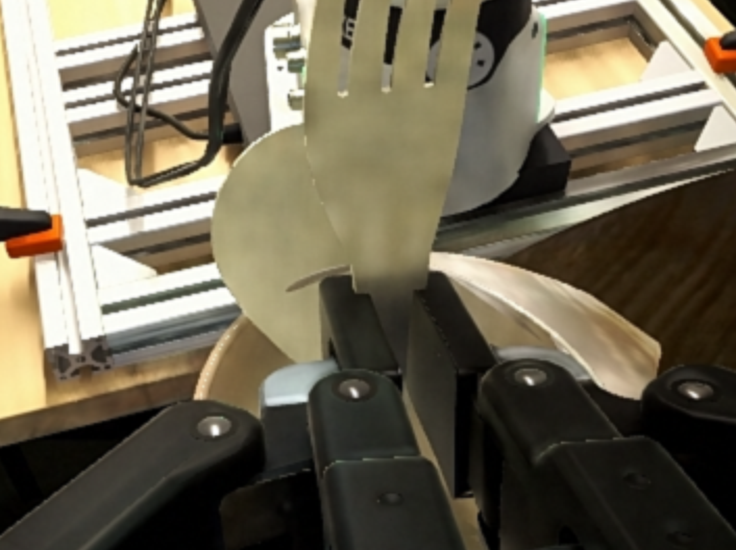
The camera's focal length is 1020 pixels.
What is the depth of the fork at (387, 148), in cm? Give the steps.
True size ≈ 2.4 cm
Edge pixels: (304, 133), (454, 160)
Apparent size = √((454 − 304)² + (160 − 133)²) = 152 px
Distance from the camera = focal length × true size / apparent size = 1020 × 2.4 / 152 = 16.1 cm
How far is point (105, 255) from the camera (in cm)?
65.6
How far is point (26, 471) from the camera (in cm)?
87.4
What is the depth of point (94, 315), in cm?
62.2
